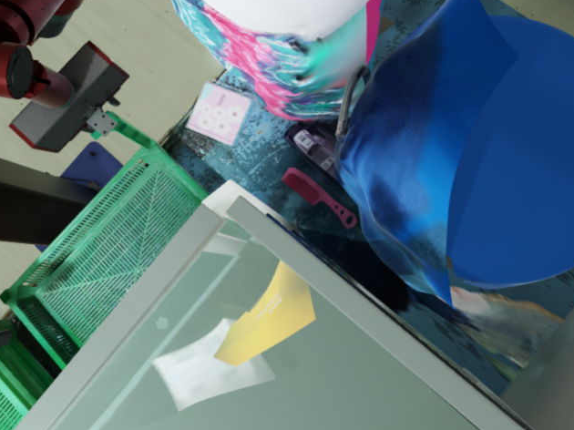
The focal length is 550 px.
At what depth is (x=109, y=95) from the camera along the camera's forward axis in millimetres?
750

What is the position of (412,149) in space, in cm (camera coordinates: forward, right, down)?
(69.5, 15.8, -8.3)

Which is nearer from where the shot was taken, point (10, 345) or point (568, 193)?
point (568, 193)

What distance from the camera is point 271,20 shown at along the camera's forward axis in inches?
24.50

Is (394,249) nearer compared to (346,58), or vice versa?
(346,58)

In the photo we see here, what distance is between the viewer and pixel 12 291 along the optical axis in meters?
1.047

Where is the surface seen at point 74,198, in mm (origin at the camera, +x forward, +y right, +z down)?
(1632, -636, -53)

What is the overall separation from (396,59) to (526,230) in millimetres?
268

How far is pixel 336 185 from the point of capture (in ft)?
3.363

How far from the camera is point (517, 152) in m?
0.707

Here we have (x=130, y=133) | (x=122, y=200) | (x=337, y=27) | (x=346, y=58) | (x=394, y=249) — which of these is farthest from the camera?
(x=122, y=200)

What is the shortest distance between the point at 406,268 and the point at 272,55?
1.265 feet

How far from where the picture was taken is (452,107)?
2.139 ft

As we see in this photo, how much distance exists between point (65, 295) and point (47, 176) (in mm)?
651

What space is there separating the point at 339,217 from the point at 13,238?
36.37 inches

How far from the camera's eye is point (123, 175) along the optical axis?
1045mm

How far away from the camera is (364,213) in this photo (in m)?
0.860
